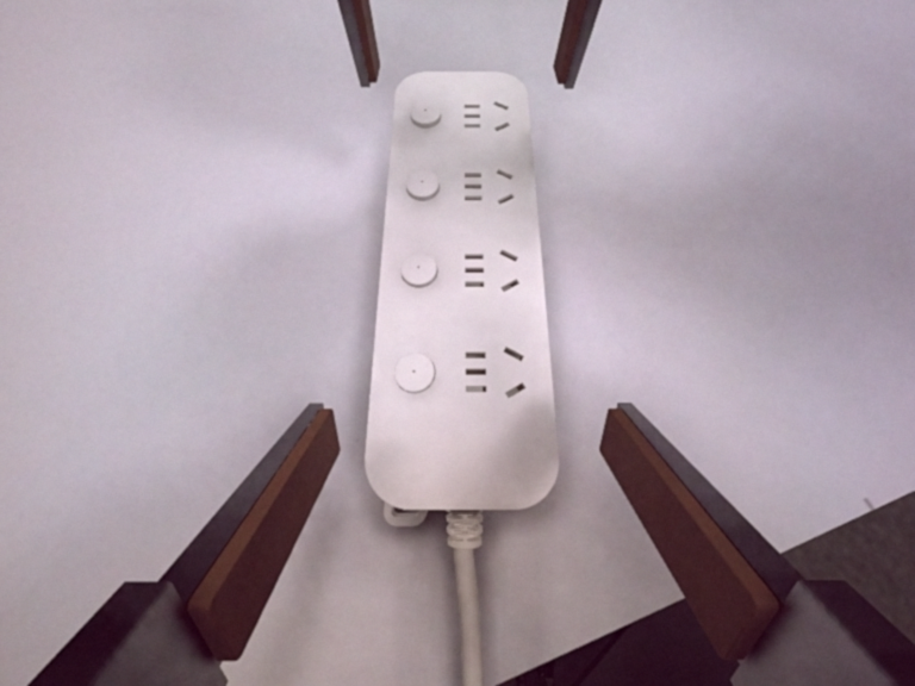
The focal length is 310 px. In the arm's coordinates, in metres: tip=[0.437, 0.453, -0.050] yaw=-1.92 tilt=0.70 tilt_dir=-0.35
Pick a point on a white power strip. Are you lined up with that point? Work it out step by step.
White power strip: at (428, 412)
Going straight down, the gripper lands at: (467, 430)
Error right in the image: about -0.014 m
Error up in the image: about 0.007 m
Image right, in the arm's axes = (cos(yaw), sin(yaw)) = (cos(-1.92), sin(-1.92)) = (-0.342, -0.940)
Image up, in the arm's axes = (-sin(yaw), cos(yaw)) = (0.940, -0.342)
Move = error right * image right + error up * image up = -0.014 * (-0.342, -0.940) + 0.007 * (0.940, -0.342) = (0.011, 0.011) m
New position = tip + move = (0.437, 0.453) + (0.011, 0.011) = (0.448, 0.464) m
Distance to move = sqrt(0.011^2 + 0.011^2) = 0.016 m
Lined up (within 0.02 m)? 0.016 < 0.02, so yes
